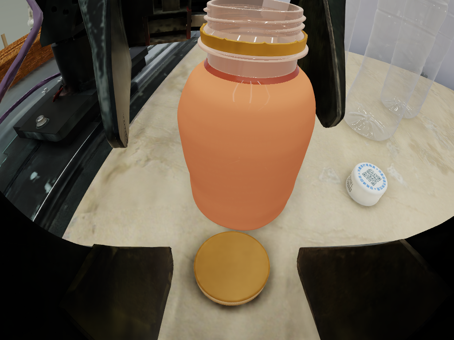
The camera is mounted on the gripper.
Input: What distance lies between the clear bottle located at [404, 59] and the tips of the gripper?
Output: 6.9 inches
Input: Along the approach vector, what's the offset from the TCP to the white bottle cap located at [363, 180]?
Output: 1.8 inches
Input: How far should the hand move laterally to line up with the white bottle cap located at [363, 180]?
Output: Right: 3.5 inches
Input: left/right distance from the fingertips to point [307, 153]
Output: Right: 2.4 inches
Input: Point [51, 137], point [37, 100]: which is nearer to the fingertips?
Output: Point [51, 137]
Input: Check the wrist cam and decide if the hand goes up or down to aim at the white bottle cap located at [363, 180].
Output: Up
